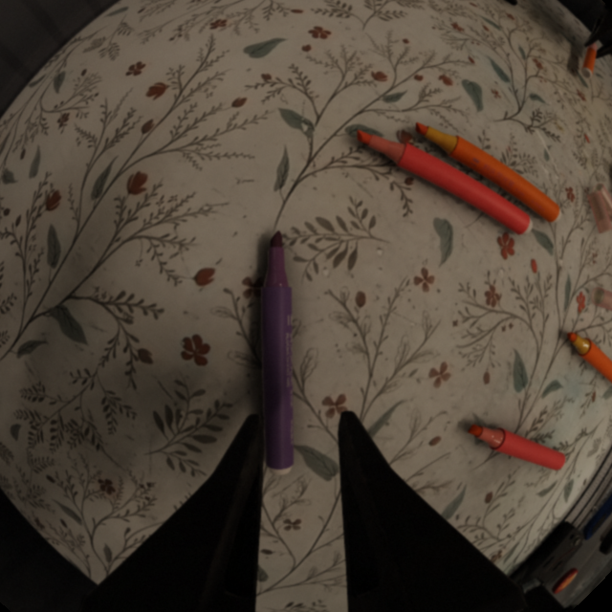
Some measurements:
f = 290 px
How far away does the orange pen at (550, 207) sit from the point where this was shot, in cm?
14.3 cm
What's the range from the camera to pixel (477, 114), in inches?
6.2 in
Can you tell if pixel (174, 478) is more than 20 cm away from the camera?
nope
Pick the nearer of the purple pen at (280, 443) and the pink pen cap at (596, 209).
the purple pen
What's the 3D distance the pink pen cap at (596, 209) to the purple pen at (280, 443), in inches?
11.8 in
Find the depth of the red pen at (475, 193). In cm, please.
14.0 cm
